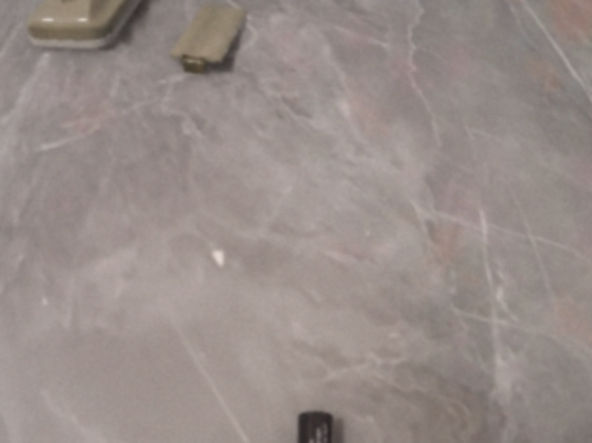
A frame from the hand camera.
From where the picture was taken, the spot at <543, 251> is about 185 mm away.
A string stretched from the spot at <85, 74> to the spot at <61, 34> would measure 27 mm.
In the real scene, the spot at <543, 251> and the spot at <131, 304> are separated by 154 mm, point to point.
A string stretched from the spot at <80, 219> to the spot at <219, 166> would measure 56 mm.
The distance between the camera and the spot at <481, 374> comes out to 154 mm.
